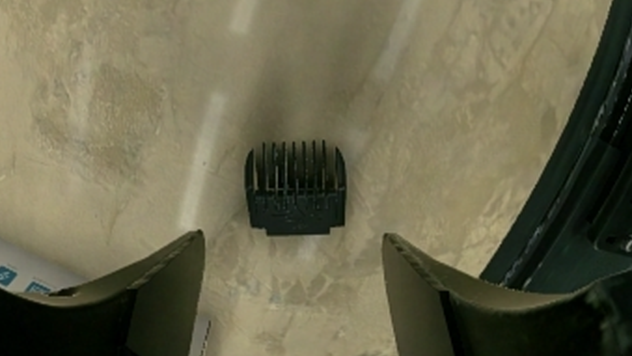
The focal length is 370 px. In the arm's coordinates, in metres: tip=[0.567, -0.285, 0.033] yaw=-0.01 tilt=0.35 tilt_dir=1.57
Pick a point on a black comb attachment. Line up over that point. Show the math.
Black comb attachment: pixel (284, 202)
Going straight down, the gripper lands at: (293, 172)
Gap right in the image ~ -0.005 m
Gap up in the image ~ -0.008 m
Image right, in the arm's axes = (cos(yaw), sin(yaw)) = (cos(-0.01), sin(-0.01)) = (1.000, -0.010)
Image up, in the arm's axes = (-sin(yaw), cos(yaw)) = (0.010, 1.000)
Move = gap right * image right + gap up * image up = -0.005 * (1.000, -0.010) + (-0.008) * (0.010, 1.000) = (-0.005, -0.008) m
Target = tip + move = (0.567, -0.285) + (-0.005, -0.008) = (0.562, -0.293) m
Distance to move = sqrt((-0.005)**2 + (-0.008)**2) = 0.009 m
Lined up to begin with (within 0.02 m)? 0.009 < 0.02, so yes
